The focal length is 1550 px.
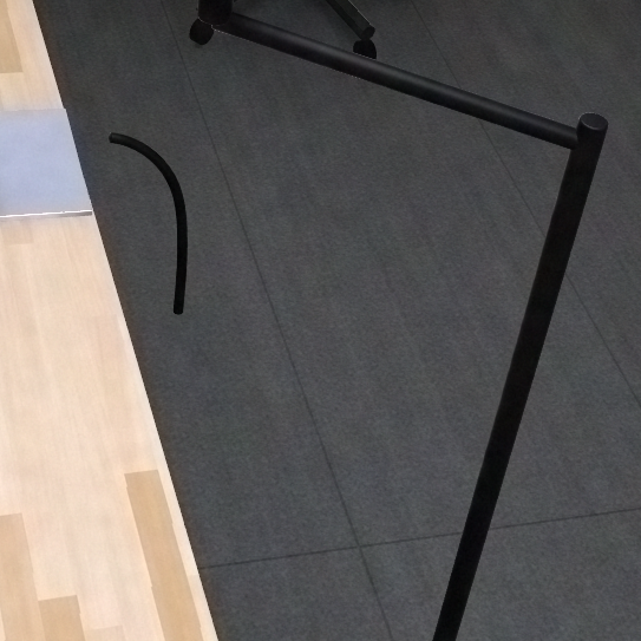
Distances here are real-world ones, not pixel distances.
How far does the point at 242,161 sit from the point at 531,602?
119.3cm

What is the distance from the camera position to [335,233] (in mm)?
3043

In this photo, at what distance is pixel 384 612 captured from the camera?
2361 millimetres

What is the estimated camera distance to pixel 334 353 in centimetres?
278.4

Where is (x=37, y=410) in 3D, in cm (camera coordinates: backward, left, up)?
(-151.4, 27.5, -8.7)

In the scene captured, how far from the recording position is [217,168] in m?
3.154

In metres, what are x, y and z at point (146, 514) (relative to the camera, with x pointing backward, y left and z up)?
(-1.432, 0.160, -0.179)

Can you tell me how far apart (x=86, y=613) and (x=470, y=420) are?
4.710 ft

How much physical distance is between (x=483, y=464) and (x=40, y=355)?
49.3 centimetres

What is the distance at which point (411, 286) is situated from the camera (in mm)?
2951

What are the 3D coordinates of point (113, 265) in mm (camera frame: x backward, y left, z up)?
(-2892, 381, 102)

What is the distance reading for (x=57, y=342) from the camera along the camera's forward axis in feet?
5.208

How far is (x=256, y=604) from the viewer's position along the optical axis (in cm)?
234.2

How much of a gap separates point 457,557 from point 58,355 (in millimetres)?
458

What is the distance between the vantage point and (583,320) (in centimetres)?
293.7

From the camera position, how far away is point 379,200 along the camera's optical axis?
3141 mm
